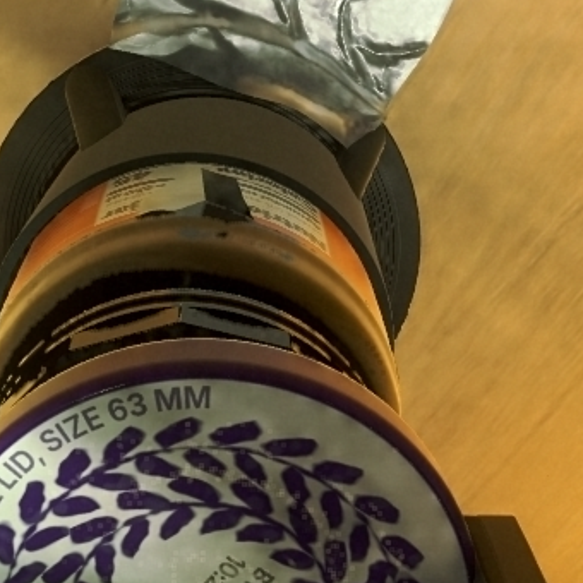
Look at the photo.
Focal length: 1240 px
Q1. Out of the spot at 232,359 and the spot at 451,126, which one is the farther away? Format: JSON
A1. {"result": "spot at 451,126"}

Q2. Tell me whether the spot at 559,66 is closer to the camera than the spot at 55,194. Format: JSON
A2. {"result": false}

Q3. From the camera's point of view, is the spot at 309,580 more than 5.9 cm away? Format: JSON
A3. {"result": true}

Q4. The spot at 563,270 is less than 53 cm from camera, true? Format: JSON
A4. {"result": true}

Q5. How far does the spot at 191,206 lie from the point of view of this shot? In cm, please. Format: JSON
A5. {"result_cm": 19.8}

